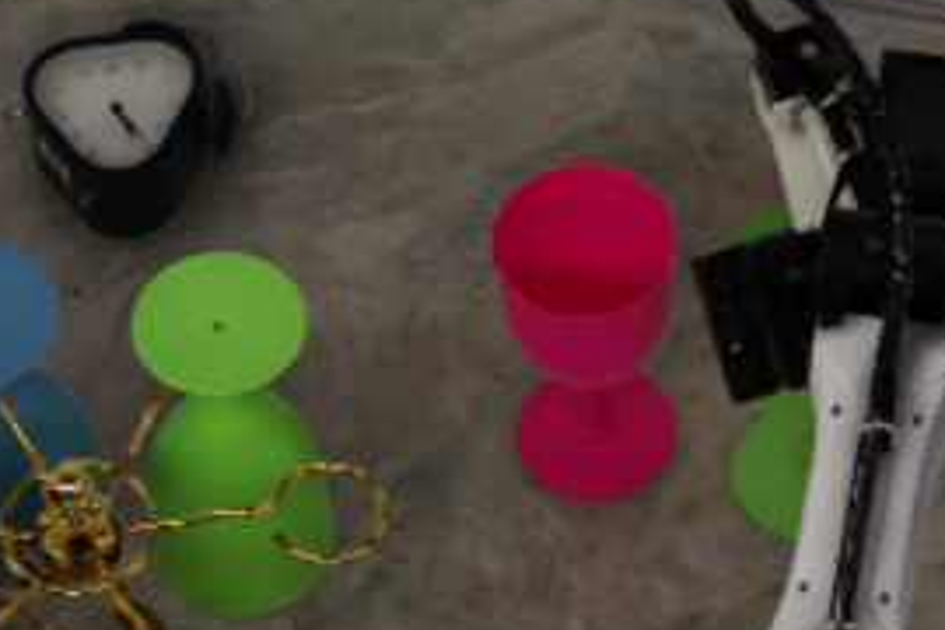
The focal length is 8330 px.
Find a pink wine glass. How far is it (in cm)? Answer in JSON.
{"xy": [586, 243], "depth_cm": 381.8}
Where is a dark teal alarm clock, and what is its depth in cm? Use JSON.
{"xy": [134, 134], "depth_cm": 393.0}
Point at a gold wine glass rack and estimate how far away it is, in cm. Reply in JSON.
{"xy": [64, 540], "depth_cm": 351.1}
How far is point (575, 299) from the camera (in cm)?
383.3
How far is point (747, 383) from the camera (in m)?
3.602
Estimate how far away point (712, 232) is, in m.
3.950
